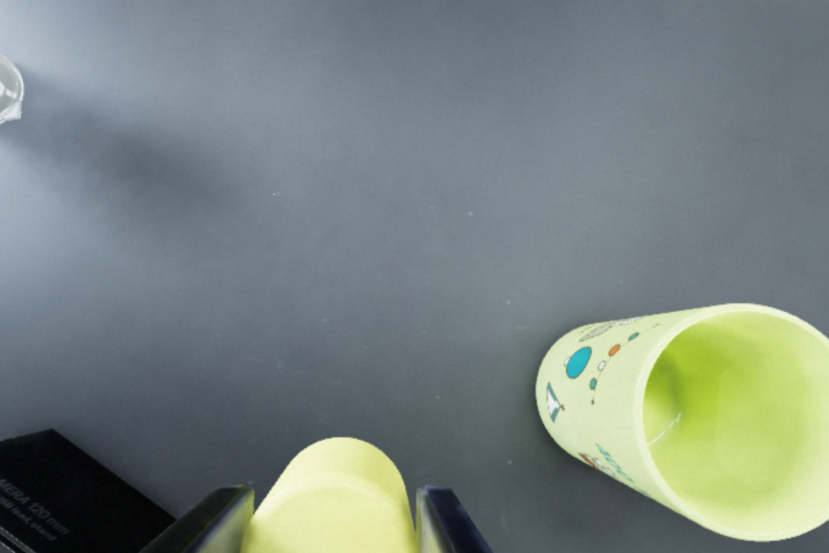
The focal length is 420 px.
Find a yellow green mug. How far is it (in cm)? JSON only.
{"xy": [754, 423], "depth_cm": 19.0}
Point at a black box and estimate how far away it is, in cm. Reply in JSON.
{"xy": [54, 492], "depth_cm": 20.2}
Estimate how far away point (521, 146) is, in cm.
26.2
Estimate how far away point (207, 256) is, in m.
0.26
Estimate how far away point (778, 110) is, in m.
0.26
